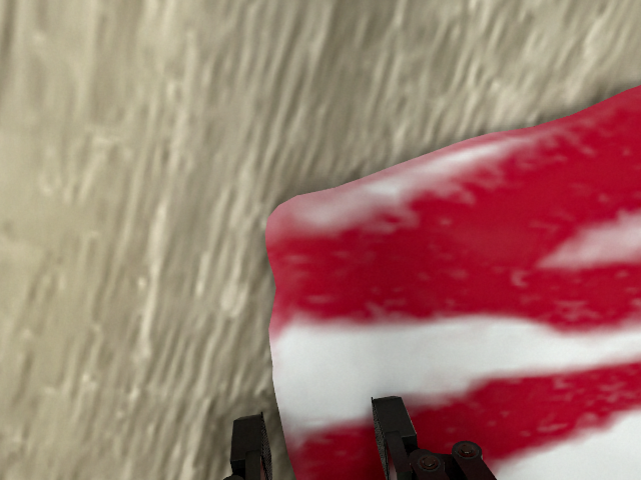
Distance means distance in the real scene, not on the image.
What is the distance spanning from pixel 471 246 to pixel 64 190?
10.7 centimetres

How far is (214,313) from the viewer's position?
16.7cm

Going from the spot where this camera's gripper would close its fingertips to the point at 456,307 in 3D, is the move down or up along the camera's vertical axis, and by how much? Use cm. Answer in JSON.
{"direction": "up", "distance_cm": 3.6}

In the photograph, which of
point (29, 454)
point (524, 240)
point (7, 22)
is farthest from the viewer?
point (29, 454)

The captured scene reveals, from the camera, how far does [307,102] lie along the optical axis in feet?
0.48

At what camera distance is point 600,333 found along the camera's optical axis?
173 mm

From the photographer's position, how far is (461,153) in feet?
0.49

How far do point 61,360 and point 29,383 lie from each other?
0.042ft

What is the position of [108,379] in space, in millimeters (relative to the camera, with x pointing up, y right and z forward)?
(-41, -63, 173)

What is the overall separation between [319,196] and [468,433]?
9.0 cm

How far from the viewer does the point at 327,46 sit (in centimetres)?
14.2

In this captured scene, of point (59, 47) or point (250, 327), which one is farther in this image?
point (250, 327)

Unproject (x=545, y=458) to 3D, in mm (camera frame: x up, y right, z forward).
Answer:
(-69, 71, 190)

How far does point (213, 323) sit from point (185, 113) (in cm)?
6.0

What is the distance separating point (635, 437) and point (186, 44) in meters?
0.18

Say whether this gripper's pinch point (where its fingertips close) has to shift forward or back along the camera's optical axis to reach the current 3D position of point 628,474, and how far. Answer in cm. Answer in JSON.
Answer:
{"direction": "forward", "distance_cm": 2.0}

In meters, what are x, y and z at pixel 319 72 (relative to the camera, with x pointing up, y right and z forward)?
(0.041, 0.000, 0.144)

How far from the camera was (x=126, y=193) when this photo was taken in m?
0.15

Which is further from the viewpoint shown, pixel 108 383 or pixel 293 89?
pixel 108 383

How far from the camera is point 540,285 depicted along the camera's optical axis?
0.16 m

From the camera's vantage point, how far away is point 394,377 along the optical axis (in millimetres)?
172

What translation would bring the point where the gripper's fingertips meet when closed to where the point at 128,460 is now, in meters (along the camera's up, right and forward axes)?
(-0.016, -0.061, 0.009)

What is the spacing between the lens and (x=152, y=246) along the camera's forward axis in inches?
6.20

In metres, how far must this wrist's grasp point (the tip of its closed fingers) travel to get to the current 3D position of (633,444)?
0.10

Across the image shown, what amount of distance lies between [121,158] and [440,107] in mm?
82

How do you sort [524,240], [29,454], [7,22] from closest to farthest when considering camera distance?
[7,22], [524,240], [29,454]

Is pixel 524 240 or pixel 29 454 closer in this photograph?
pixel 524 240
